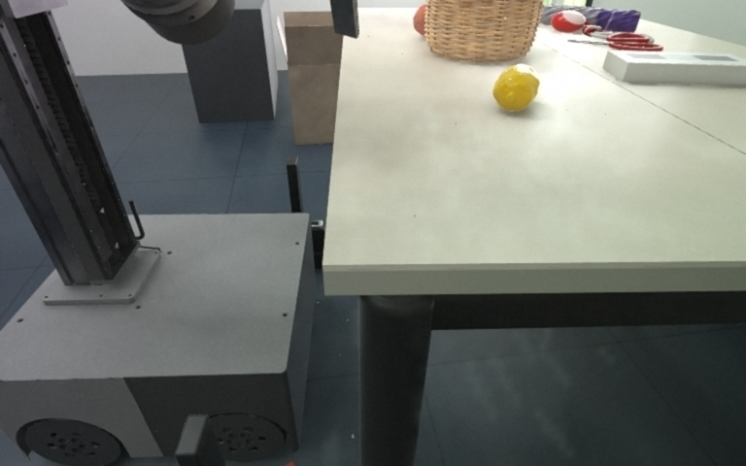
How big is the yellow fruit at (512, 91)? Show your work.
Actual size ≈ 6.2 cm
Edges: (499, 105), (534, 70)
Size in pixels = sqrt((534 - 499)^2 + (105 - 70)^2) = 49 px
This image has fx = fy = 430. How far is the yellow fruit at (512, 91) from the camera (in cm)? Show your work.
Depth = focal length * actual size / size in pixels = 430 * 6.2 / 49 = 54.4 cm
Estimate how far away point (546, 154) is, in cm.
42.8
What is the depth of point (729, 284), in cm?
30.4
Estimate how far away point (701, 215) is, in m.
0.339
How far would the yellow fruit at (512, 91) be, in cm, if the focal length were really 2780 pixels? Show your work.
Depth = focal length * actual size / size in pixels = 2780 * 6.2 / 49 = 351.8 cm
